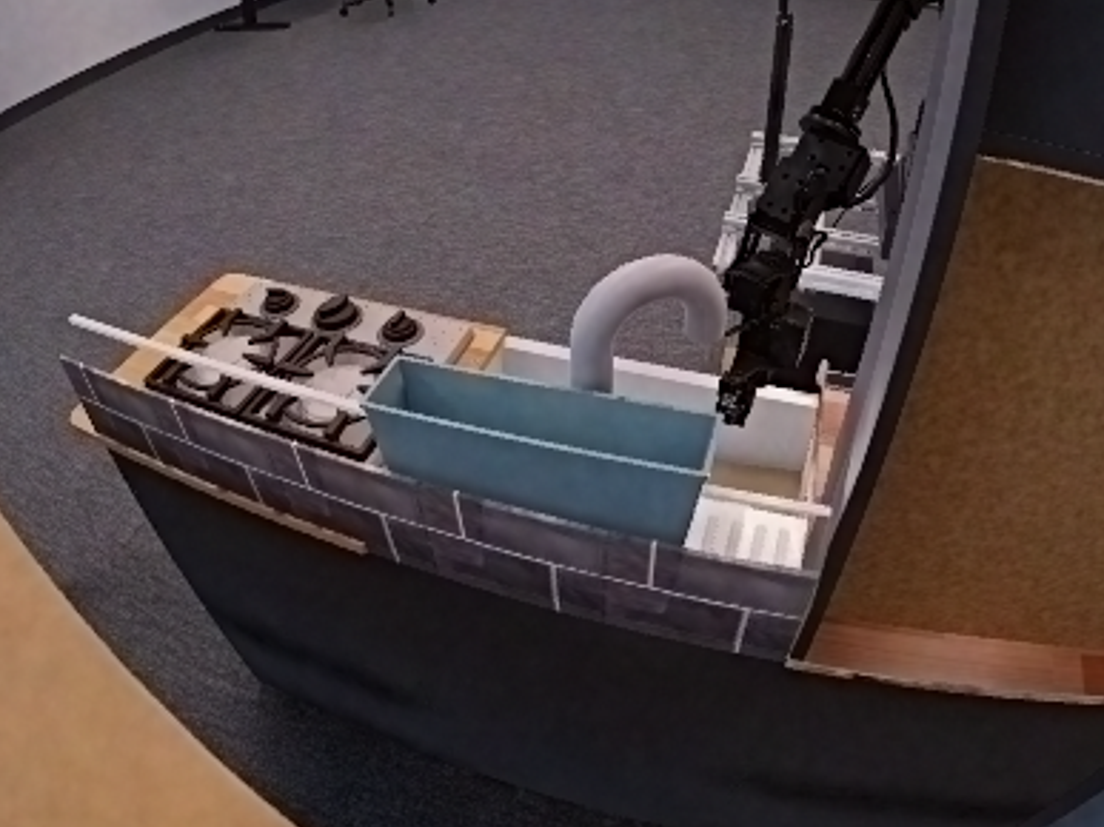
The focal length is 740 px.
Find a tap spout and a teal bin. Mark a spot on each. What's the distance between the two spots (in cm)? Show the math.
Tap spout: at (606, 317), depth ≈ 42.0 cm
Teal bin: at (631, 451), depth ≈ 44.9 cm
Difference across the image ≈ 8.4 cm
Depth difference = 44.9 - 42.0 = 2.9 cm
Distance = sqrt(difference across the image^2 + depth difference^2) = sqrt(8.4^2 + 2.9^2) = 8.9 cm
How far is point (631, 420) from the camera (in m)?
0.439
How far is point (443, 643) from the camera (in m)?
0.592
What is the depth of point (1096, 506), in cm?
35.8
